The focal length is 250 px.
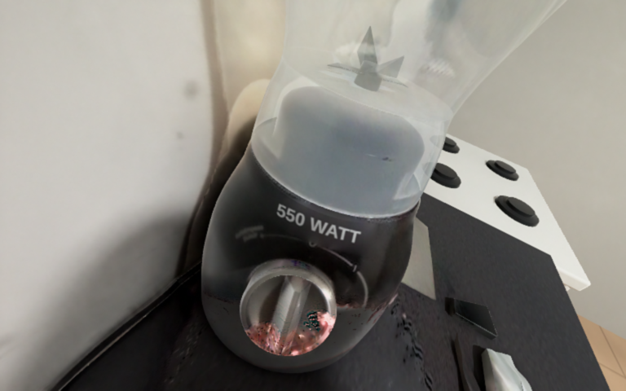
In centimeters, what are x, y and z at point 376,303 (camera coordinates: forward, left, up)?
(16.2, -4.1, -7.0)

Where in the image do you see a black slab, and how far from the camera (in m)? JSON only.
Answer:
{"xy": [470, 318], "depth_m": 0.279}

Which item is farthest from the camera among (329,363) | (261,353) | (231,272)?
(329,363)

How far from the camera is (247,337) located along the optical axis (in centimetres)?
17.2

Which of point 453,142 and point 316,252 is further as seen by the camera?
point 453,142

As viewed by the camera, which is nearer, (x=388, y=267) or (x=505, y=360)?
(x=388, y=267)

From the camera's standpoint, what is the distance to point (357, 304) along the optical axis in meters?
0.151

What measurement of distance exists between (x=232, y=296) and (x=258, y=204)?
65mm

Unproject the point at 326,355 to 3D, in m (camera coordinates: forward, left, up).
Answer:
(0.184, -0.010, -0.118)

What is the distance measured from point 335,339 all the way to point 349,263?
0.065 meters

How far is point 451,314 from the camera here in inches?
11.18

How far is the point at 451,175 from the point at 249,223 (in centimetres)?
57.4

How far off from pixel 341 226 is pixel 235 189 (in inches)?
2.88

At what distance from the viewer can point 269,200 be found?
0.135 meters

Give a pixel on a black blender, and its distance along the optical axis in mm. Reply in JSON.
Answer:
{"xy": [292, 308], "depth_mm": 122}

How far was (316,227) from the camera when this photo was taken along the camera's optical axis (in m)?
0.130

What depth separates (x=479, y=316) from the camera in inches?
11.20

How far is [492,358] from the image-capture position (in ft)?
0.810

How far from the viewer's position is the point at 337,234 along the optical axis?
0.131 m
